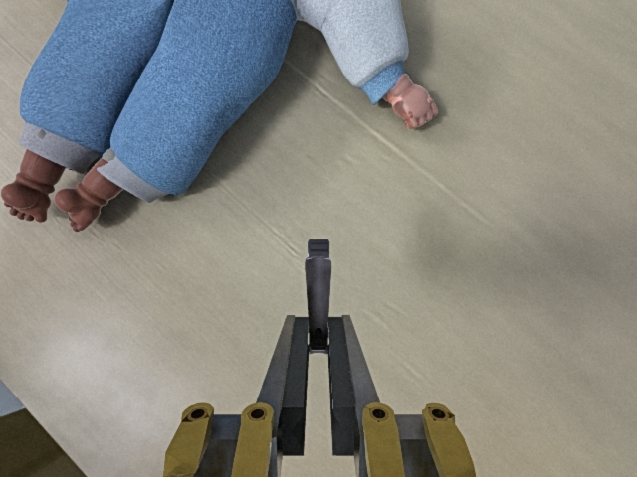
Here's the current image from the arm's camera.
Measured point to point, the nail clipper at pixel x=314, y=267 and pixel x=151, y=319 are 22.0 cm apart.
From the lens, the baby doll at pixel x=145, y=61 is about 29.7 cm away.
The estimated depth of the nail clipper at pixel x=314, y=267 from the camera is 16.5 cm.
The photo places pixel x=151, y=319 at a depth of 30.9 cm.
